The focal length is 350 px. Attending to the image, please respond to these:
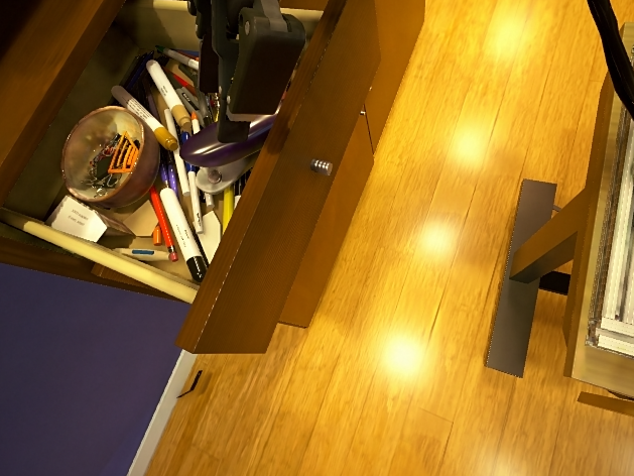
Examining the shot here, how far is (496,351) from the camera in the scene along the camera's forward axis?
1.033 meters

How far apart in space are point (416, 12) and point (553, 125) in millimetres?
690

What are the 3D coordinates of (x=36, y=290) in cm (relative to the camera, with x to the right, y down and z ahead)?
(-60.4, 11.4, 75.1)

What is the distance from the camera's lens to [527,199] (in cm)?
113.8

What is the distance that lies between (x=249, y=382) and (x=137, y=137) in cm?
109.2

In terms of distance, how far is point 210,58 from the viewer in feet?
0.830

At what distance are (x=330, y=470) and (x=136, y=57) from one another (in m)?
1.238

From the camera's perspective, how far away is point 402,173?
4.552ft

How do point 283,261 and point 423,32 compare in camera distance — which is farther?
point 423,32

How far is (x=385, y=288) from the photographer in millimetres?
1270

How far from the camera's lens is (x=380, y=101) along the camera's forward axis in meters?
1.288

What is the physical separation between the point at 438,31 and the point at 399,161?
2.151ft

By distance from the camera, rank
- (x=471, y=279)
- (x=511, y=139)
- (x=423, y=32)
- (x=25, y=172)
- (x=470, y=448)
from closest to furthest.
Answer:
1. (x=25, y=172)
2. (x=470, y=448)
3. (x=471, y=279)
4. (x=511, y=139)
5. (x=423, y=32)

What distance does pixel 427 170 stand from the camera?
1.365 metres

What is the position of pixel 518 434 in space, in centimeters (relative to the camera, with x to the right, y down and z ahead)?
(60.3, 58.6, 104.5)

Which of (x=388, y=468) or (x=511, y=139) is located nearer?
(x=388, y=468)

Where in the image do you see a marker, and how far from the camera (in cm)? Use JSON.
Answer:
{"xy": [167, 195], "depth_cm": 37.9}

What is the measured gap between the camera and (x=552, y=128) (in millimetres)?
1293
